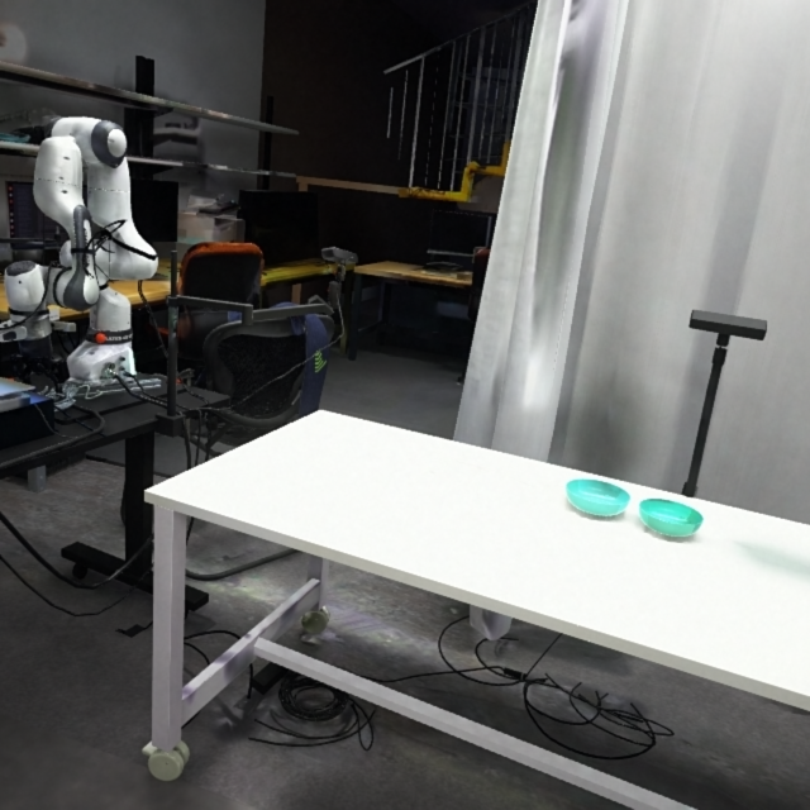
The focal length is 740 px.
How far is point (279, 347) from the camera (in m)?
2.636
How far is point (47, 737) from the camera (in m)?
1.860
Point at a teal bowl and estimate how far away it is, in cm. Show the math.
Position in the image: (592, 496)
Edges: (565, 489), (627, 504)
Span in pixels = sqrt((627 - 565)^2 + (504 - 489)^2) = 64 px
Real span ≈ 14.1 cm
Depth = focal length * real span / span in pixels = 740 * 14.1 / 64 = 163.0 cm
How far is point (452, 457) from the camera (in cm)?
197.3
